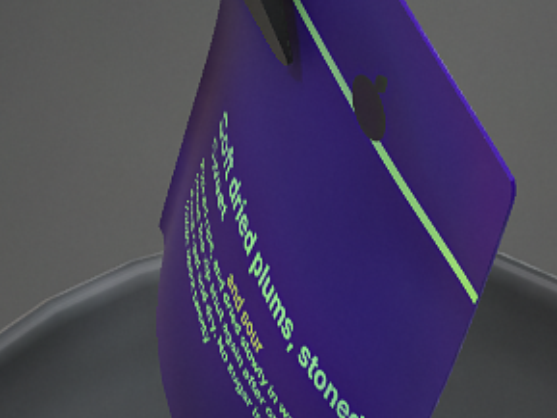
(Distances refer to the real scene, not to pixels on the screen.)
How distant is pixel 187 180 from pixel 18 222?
543 mm

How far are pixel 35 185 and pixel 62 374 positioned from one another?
36.0 cm

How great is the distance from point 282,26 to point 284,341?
83 millimetres

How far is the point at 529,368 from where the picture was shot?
3.895ft

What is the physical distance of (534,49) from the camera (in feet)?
5.119

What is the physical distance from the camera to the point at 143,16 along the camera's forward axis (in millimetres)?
1573

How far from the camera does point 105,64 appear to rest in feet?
5.122

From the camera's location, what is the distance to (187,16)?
1573 millimetres

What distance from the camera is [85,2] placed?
1.577 meters

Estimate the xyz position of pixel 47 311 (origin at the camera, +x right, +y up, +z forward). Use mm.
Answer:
(-66, -29, 1159)

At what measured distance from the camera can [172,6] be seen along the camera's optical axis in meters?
1.575

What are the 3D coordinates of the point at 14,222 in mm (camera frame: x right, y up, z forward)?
(-99, -5, 1523)

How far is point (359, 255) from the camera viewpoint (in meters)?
0.888

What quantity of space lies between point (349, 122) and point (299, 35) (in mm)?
25

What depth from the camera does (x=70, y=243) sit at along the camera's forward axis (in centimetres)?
151.7

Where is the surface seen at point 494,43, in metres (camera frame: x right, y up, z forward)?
(0.083, 0.064, 1.562)
